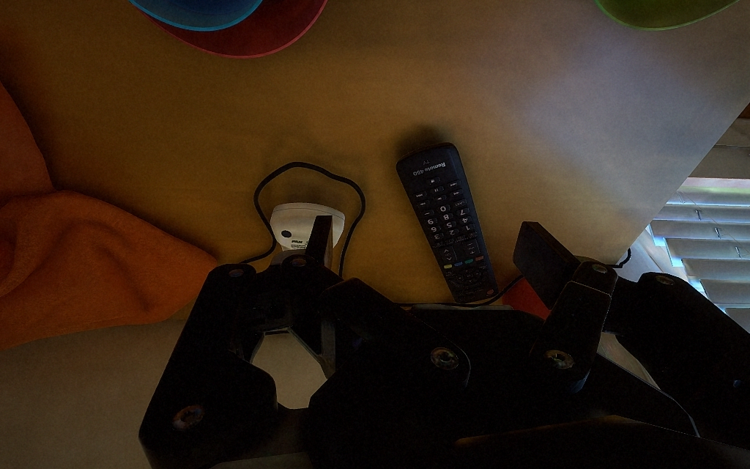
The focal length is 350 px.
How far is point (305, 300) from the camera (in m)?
0.113
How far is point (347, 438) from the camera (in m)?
0.064
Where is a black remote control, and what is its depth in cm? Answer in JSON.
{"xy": [446, 221], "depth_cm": 31.9}
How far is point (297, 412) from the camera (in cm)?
7.6
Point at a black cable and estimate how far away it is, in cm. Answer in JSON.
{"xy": [255, 196], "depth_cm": 28.3}
